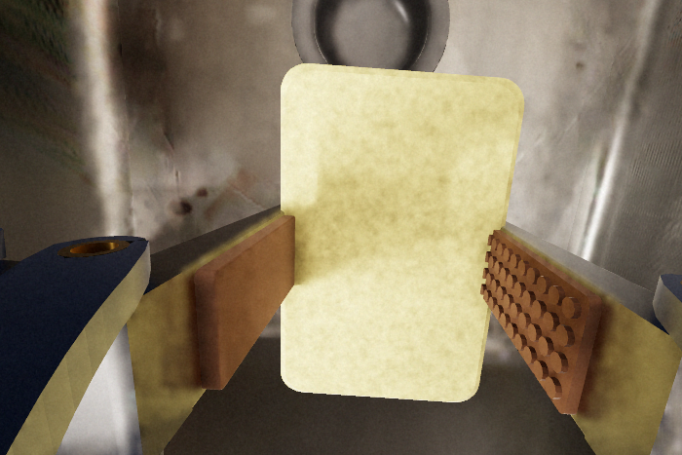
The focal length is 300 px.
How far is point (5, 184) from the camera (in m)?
0.166
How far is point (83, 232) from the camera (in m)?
0.213
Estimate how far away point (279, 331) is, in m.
0.247
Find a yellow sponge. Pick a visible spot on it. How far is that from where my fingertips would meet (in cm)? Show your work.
Where the fingertips would meet: pixel (389, 240), depth: about 10.0 cm
Yellow sponge: pixel (382, 249), depth: about 8.2 cm
Ahead = object depth - fingertip depth = 8.2 - 10.0 = -1.8 cm
Right of the fingertips: about -0.2 cm
Down from the fingertips: about 0.1 cm
Distance = sqrt(ahead^2 + right^2 + down^2) = sqrt((-1.8)^2 + (-0.2)^2 + 0.1^2) = 1.8 cm
